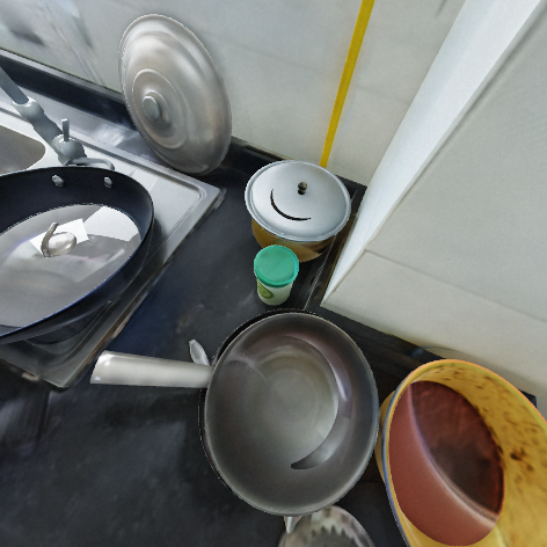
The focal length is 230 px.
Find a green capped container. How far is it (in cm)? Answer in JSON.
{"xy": [282, 296], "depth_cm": 34.8}
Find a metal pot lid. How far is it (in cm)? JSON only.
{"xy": [169, 118], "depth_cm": 38.5}
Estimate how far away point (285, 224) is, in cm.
32.3
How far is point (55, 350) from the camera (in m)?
0.314
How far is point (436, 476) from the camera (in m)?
0.273
